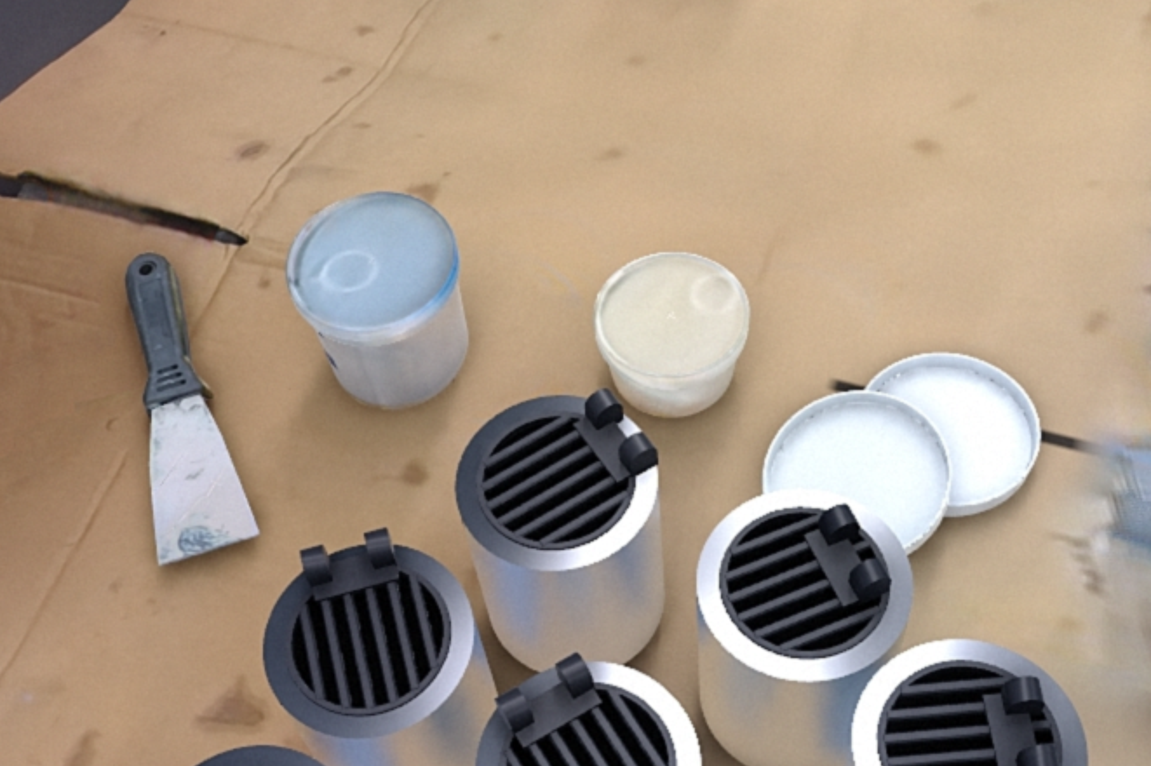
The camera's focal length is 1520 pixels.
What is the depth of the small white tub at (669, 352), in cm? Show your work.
True size ≈ 8.3 cm
Edges: (672, 252), (672, 417)
Size in the image = 417 - 252 = 165 px
Depth = focal length * true size / size in the image = 1520 * 8.3 / 165 = 76.5 cm
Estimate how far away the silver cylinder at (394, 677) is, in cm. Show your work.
True size ≈ 8.0 cm
Edges: (285, 712), (483, 650)
Size in the image = sqrt((483 - 285)^2 + (712 - 650)^2) = 207 px
Depth = focal length * true size / size in the image = 1520 * 8.0 / 207 = 58.7 cm
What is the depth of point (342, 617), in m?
0.60
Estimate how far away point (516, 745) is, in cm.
56.9
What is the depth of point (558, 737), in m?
0.56
